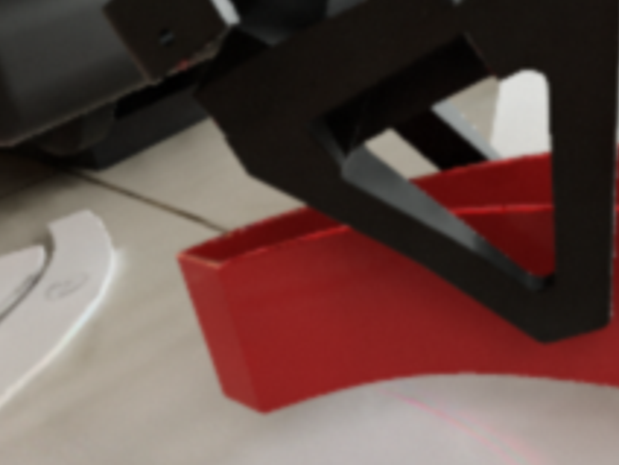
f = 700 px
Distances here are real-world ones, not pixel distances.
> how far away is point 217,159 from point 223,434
236 millimetres
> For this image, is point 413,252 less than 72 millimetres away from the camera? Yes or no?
no
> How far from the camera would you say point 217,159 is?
400 millimetres
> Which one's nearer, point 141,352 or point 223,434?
point 223,434
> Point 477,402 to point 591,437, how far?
28 millimetres
